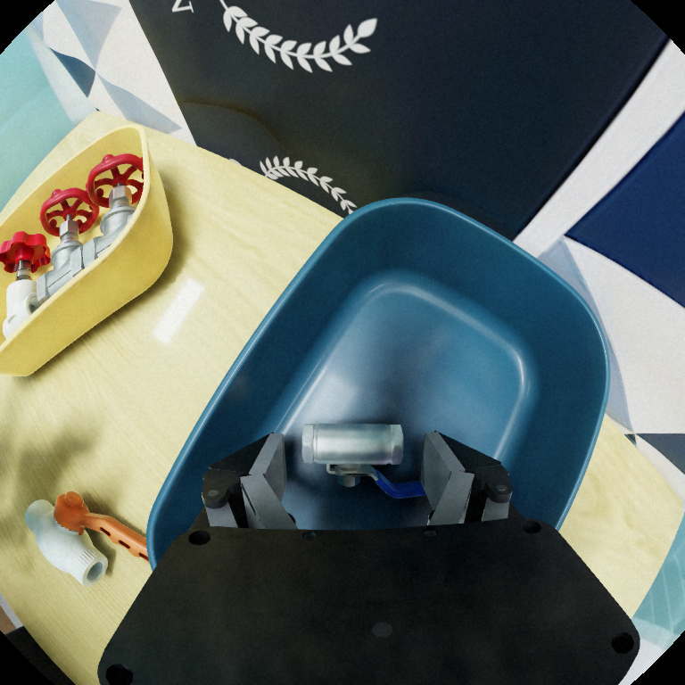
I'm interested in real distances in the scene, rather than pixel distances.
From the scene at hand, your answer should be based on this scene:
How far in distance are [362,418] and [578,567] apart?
0.147 metres

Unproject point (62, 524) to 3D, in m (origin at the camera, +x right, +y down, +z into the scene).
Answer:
(-0.195, 0.127, 0.124)

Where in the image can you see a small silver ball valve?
[345, 440]

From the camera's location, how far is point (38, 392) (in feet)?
0.588

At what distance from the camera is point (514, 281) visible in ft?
0.496

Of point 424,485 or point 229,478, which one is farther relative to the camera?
point 424,485

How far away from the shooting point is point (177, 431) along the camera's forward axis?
0.176 metres

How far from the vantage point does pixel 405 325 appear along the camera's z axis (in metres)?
0.192

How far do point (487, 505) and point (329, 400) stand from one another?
113 mm

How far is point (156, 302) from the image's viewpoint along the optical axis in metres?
0.199

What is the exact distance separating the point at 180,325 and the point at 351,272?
12.3cm

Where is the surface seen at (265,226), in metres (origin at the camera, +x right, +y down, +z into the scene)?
(-0.057, -0.086, 0.214)

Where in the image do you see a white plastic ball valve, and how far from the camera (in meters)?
[70, 515], 0.129 meters

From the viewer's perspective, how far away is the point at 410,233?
161 mm

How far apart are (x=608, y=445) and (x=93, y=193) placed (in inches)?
18.47

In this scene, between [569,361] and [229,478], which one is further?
[569,361]

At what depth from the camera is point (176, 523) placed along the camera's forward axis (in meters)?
0.117

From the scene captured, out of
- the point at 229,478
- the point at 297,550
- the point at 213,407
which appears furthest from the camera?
the point at 213,407

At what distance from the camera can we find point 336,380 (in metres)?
0.183
